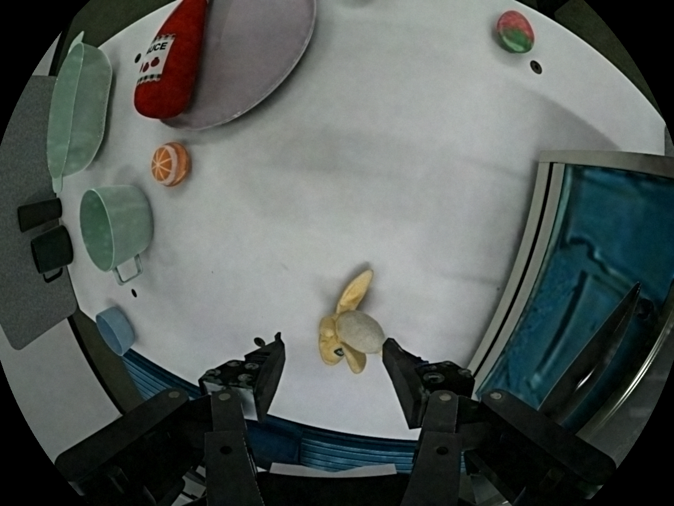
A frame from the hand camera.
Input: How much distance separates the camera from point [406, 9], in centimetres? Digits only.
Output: 17.0
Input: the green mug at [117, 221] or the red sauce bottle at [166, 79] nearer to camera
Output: red sauce bottle
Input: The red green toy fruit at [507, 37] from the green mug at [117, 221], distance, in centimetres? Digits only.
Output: 52.0
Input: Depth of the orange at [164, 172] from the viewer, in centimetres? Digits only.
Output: 23.6
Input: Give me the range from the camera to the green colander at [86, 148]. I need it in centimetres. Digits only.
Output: 22.8
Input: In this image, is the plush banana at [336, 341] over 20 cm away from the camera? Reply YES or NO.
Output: YES
